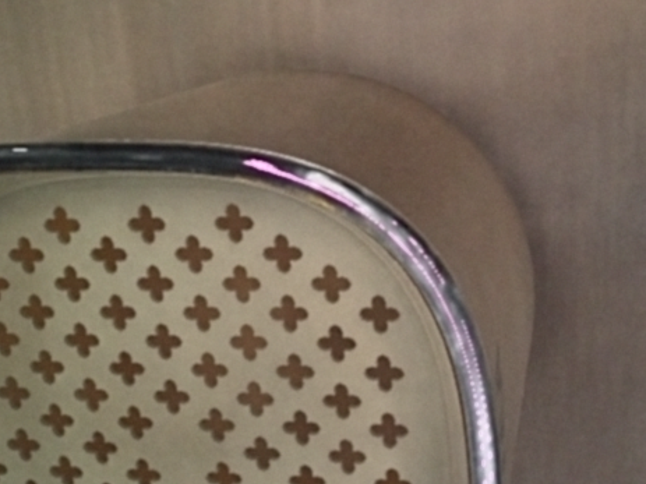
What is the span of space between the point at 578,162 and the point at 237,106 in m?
0.103

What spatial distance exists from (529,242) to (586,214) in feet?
0.058

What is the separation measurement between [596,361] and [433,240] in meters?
0.133

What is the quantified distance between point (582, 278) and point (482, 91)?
0.059 meters

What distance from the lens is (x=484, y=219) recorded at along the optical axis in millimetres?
260

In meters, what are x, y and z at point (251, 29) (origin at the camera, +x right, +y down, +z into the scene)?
(-0.020, -0.059, 0.322)

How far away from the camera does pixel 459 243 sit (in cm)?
22.5

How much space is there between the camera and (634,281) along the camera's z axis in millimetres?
314

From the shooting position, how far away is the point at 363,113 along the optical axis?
264mm

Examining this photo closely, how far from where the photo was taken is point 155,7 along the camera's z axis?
0.327 m

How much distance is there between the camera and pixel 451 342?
0.632 feet

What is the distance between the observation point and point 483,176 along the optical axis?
0.289m

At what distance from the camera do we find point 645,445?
32.8cm

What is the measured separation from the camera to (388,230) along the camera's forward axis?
7.44 inches

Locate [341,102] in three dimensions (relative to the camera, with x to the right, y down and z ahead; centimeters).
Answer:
(0.4, -3.3, 27.1)

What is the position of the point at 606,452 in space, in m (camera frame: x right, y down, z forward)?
(0.083, 0.062, 0.331)

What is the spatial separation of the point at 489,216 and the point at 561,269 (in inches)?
2.38
